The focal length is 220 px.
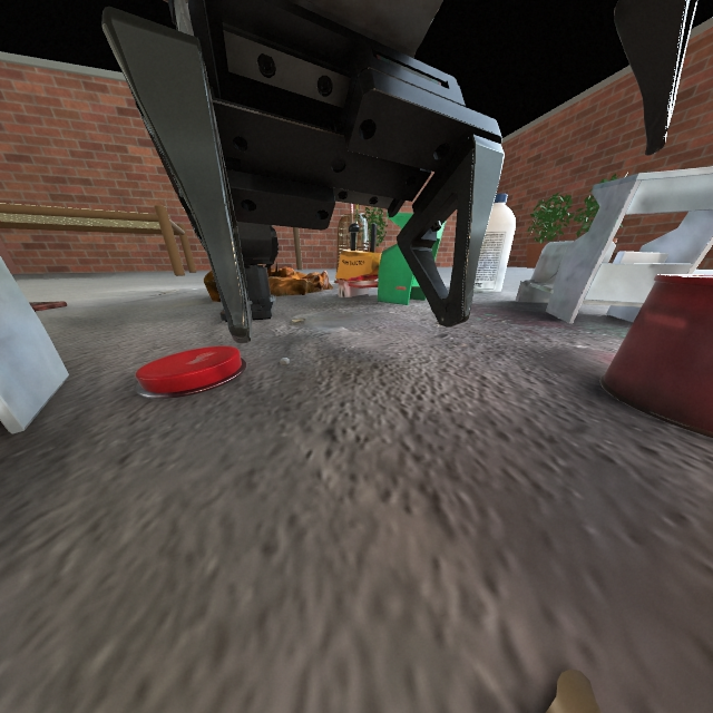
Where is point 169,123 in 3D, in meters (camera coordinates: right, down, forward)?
(-0.047, -0.059, 0.056)

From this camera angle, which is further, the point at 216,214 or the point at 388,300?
the point at 388,300

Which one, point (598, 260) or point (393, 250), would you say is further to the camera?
point (393, 250)

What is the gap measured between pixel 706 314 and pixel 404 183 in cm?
15.4

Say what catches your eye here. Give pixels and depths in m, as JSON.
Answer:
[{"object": "orange stained cloth", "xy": [280, 282], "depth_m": 0.555}, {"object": "white toy model", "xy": [572, 286], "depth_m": 0.302}, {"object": "red lid", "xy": [191, 380], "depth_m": 0.143}]

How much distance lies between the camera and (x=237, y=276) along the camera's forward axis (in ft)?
0.219

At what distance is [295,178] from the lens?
0.108 meters

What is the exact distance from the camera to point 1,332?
0.123 meters

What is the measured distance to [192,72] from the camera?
5.6 centimetres

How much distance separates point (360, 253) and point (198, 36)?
45.8 cm

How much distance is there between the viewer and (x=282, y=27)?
2.83 inches

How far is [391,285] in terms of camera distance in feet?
1.480

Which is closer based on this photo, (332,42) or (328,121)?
(332,42)

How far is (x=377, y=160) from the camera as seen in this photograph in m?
0.106

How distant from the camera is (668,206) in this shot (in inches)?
8.97

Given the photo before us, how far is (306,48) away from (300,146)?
0.026 meters

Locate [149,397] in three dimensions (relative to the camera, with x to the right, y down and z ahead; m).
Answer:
(-0.129, 0.025, 0.139)

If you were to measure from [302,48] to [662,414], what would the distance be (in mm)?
227
